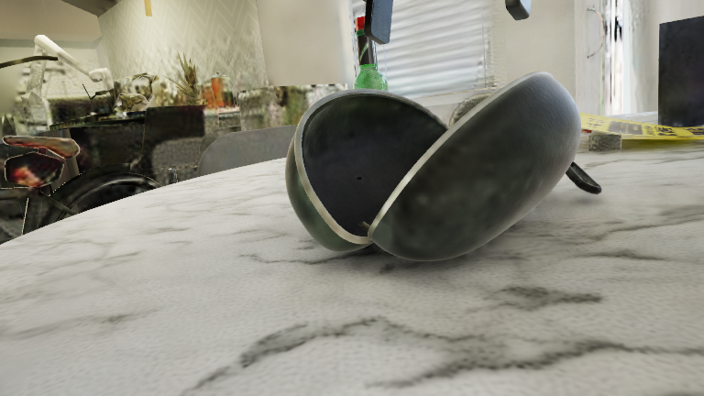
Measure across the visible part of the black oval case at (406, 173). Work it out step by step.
Real size ≈ 11.2 cm
Edge pixels: (286, 185), (574, 157)
Apparent size = √((574 − 286)² + (185 − 157)²) = 289 px
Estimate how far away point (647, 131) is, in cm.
40.2
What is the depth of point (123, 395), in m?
0.10
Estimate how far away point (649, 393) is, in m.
0.08
